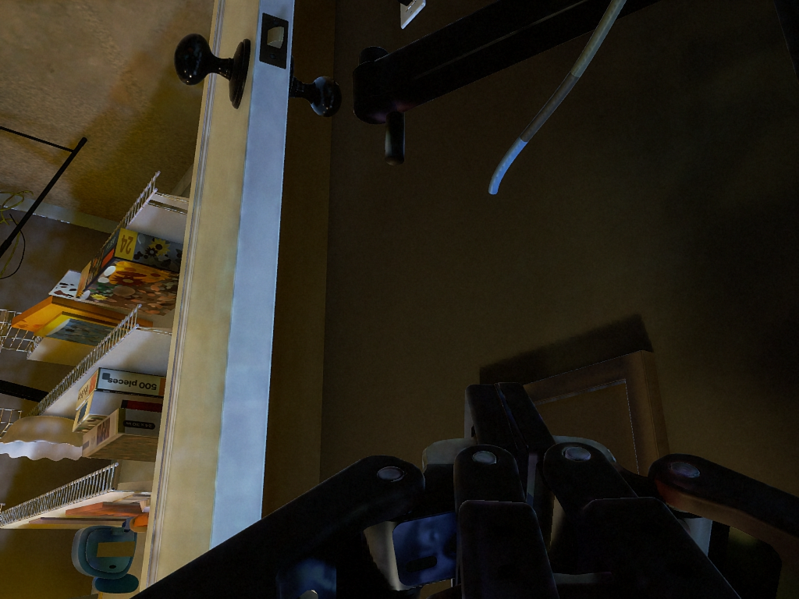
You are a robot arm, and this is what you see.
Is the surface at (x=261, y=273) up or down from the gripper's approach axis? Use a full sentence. For pointing at the surface at (x=261, y=273), the required vertical shift in the gripper's own frame is down.
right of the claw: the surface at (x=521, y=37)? yes
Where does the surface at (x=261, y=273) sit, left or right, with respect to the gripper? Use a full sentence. For alignment with the surface at (x=261, y=273), the direction of travel is left.
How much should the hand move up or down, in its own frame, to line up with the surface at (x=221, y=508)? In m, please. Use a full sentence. The up/down move of the end effector in its own frame that lines it up with the surface at (x=221, y=508) is 0.186 meters down.
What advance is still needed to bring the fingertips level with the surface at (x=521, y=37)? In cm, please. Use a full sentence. The forward distance from the fingertips along the approach axis to the surface at (x=521, y=37) is 17.3 centimeters.
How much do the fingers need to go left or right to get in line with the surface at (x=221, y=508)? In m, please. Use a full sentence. To be in line with the surface at (x=221, y=508), the fingertips should slide 0.145 meters to the left.
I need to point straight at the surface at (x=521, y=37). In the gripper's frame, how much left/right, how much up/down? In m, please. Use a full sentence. The sideways and vertical offset from the gripper's axis to the surface at (x=521, y=37) is 0.036 meters to the right and 0.112 meters up.
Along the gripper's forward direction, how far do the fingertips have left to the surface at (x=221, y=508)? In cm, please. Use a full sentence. In the gripper's forward direction, the gap from the tips to the surface at (x=221, y=508) measures 25.0 centimeters.
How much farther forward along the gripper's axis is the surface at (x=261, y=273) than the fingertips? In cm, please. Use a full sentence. The along-axis distance from the fingertips to the surface at (x=261, y=273) works out to 36.6 centimeters.
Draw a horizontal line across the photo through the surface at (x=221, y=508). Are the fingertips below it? No.
